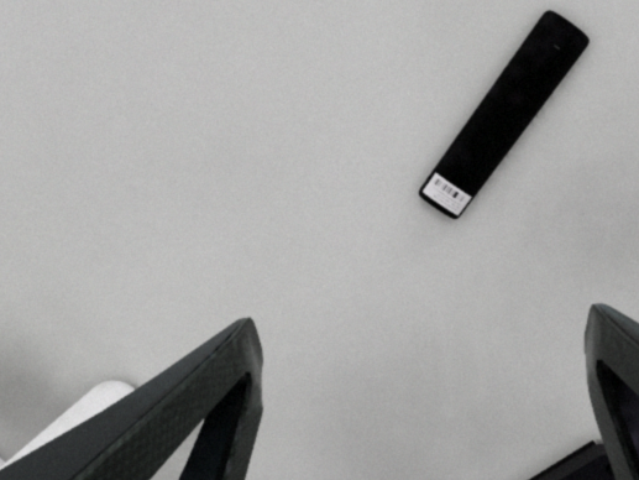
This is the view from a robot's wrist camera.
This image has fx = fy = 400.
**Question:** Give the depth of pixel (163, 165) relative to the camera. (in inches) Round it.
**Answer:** 13 in.

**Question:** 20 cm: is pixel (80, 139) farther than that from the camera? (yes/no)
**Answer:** Yes.

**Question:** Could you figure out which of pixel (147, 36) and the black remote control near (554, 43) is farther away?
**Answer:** Pixel (147, 36).

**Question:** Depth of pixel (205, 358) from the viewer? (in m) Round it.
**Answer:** 0.09 m.

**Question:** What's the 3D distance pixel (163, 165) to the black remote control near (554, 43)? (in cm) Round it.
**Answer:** 29 cm.

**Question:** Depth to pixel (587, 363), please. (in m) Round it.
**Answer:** 0.08 m.

